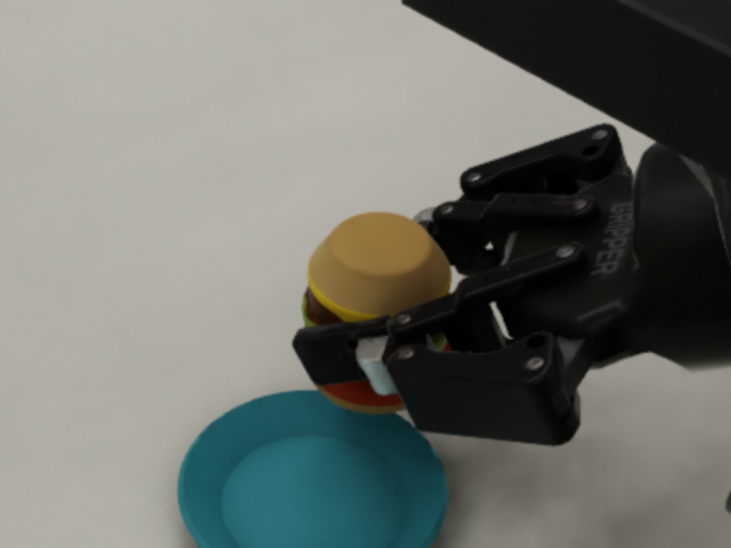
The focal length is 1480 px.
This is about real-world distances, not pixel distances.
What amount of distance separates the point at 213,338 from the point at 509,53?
356 mm

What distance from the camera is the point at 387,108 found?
2.415ft

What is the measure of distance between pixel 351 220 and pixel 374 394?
2.40 inches

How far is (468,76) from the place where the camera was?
0.763 meters

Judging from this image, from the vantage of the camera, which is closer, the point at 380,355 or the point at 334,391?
the point at 380,355

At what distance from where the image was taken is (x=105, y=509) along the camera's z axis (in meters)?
0.528

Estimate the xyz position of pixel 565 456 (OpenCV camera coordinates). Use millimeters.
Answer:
(76, 69, 559)

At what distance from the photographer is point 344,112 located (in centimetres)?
73.2

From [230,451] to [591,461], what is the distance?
136 millimetres

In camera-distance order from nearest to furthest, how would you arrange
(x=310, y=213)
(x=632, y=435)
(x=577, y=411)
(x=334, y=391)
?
(x=577, y=411), (x=334, y=391), (x=632, y=435), (x=310, y=213)

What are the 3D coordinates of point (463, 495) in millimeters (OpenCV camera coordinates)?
(36, 81, 542)

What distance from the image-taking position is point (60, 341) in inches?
23.40

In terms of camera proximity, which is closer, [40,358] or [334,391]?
[334,391]

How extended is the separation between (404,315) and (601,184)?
84mm

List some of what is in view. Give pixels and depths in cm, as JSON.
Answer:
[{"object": "toy burger", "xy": [379, 264], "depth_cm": 49.0}]

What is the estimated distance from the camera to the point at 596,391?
0.587 meters

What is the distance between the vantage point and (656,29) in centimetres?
23.6

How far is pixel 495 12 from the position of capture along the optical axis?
0.260 meters
